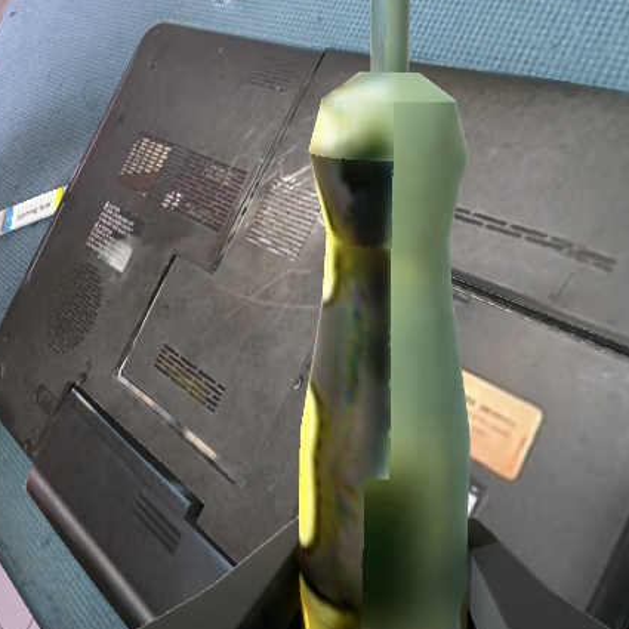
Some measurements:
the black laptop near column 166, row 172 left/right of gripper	left
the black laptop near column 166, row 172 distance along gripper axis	251 millimetres
